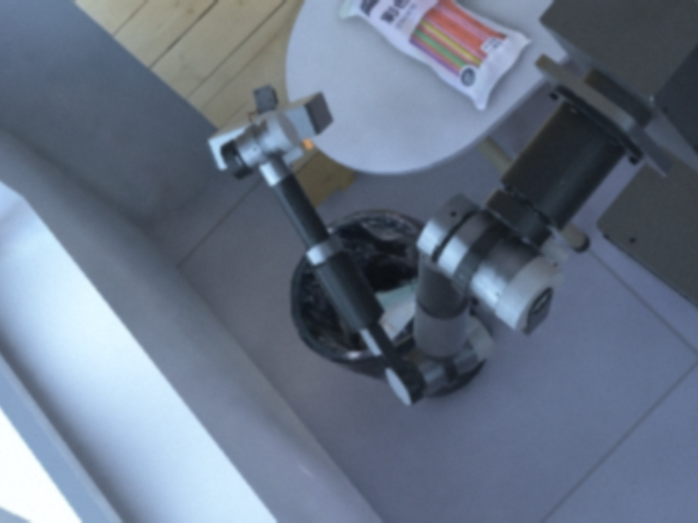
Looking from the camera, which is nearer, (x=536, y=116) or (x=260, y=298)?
(x=536, y=116)

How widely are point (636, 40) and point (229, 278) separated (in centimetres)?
143.0

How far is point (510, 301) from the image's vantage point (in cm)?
272.6

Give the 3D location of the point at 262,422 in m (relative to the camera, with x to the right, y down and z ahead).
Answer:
(-0.124, 0.231, 3.537)

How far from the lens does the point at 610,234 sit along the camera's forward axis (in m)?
3.276

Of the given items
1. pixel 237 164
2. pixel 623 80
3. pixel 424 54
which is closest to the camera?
pixel 623 80

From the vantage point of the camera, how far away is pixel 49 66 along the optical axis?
12.105ft

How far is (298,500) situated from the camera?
10.754 feet

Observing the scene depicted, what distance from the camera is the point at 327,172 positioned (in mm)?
3879

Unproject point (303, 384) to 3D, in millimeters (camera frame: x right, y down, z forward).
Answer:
(-72, 193, 3857)

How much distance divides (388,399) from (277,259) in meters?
0.334

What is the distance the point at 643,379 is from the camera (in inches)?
141.71

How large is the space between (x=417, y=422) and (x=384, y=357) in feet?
2.133

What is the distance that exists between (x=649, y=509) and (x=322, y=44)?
0.816m

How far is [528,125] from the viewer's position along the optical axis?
12.053ft

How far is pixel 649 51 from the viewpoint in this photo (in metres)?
2.669

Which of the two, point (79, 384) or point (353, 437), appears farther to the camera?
point (353, 437)

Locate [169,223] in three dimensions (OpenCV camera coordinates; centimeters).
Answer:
(-29.8, -6.4, 408.5)

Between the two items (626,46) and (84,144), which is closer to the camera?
(626,46)

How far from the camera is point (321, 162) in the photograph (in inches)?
151.82

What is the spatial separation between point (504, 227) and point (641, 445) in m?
0.906

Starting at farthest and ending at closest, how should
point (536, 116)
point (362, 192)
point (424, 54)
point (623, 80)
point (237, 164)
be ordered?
1. point (362, 192)
2. point (536, 116)
3. point (424, 54)
4. point (237, 164)
5. point (623, 80)

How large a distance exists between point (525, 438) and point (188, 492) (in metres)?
0.705
